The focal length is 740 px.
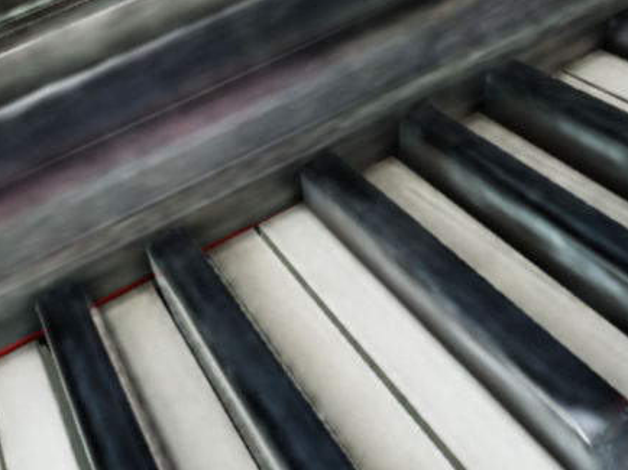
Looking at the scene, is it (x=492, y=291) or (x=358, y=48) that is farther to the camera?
(x=358, y=48)

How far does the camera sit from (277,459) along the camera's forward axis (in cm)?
11.9

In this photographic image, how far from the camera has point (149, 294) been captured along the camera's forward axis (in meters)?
0.171

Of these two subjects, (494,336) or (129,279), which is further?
(129,279)

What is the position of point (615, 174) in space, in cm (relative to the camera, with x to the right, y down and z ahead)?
(6.5, -1.3, 16.5)

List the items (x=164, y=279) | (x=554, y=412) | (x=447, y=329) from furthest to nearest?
(x=164, y=279) > (x=447, y=329) > (x=554, y=412)

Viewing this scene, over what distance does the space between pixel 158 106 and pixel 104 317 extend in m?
0.049

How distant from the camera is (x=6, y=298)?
15.7 centimetres

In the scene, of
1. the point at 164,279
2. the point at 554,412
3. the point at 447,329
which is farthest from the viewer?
the point at 164,279

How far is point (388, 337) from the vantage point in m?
0.148

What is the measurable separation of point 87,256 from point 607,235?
10.7 centimetres

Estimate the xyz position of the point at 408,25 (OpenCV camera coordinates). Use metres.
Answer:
(0.023, -0.050, 0.180)

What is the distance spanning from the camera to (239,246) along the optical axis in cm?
17.7

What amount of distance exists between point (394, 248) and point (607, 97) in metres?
0.081

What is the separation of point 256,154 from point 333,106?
0.022 m

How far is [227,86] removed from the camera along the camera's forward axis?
16.7cm

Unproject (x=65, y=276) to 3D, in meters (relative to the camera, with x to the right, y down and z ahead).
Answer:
(-0.055, 0.009, 0.162)

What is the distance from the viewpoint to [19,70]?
5.50 inches

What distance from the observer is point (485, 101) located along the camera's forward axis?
0.196 metres

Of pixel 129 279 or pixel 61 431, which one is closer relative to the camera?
pixel 61 431

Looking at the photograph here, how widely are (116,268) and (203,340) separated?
0.119ft

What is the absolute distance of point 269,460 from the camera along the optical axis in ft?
0.409

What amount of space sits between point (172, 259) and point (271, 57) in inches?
2.02
